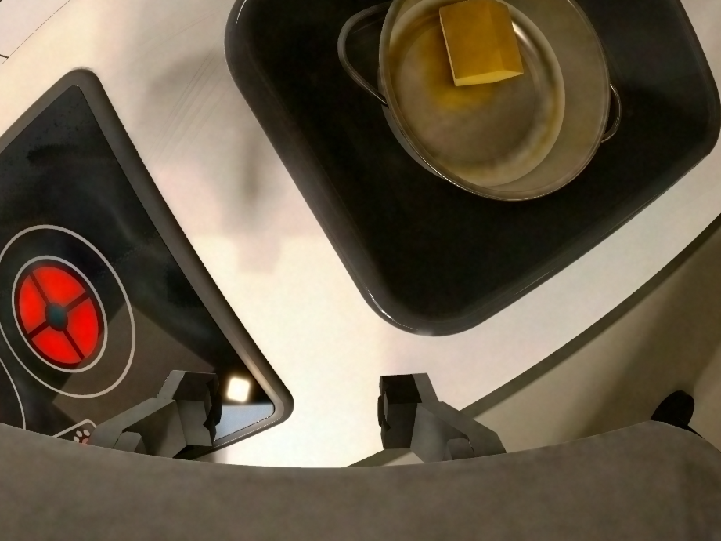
<question>You're looking through the wrist camera. How would you move to aim straight at the yellow block at (475,39) (centimeters)?</question>
<answer>Right by 8.3 cm, up by 12.7 cm.</answer>
<question>You're looking through the wrist camera. How would you move to aim straight at the silver pot at (509,116) (centimeters)?</question>
<answer>Right by 11.7 cm, up by 9.0 cm.</answer>
<question>You're looking through the wrist camera. How would you move to aim straight at the spot at pixel (247,160) (centimeters)?</question>
<answer>Left by 2.3 cm, up by 6.7 cm.</answer>
